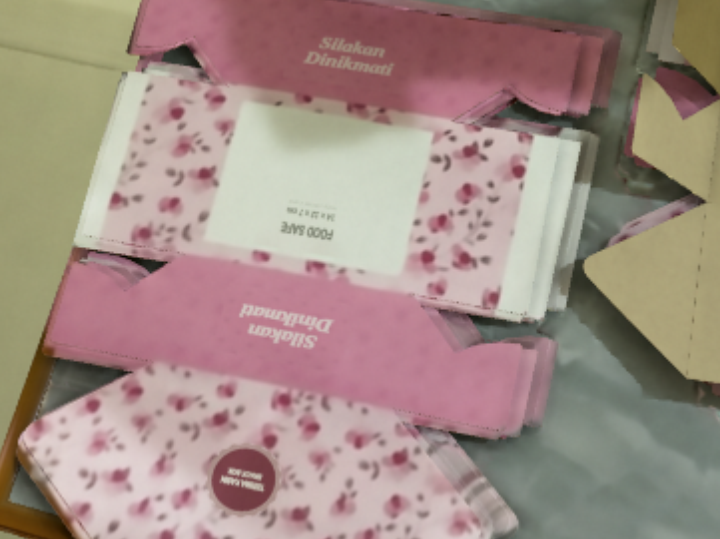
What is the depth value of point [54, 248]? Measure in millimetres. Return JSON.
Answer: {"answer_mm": 1667}
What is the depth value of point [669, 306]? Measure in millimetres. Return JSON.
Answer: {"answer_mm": 819}
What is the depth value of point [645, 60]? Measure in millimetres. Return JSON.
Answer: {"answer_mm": 899}
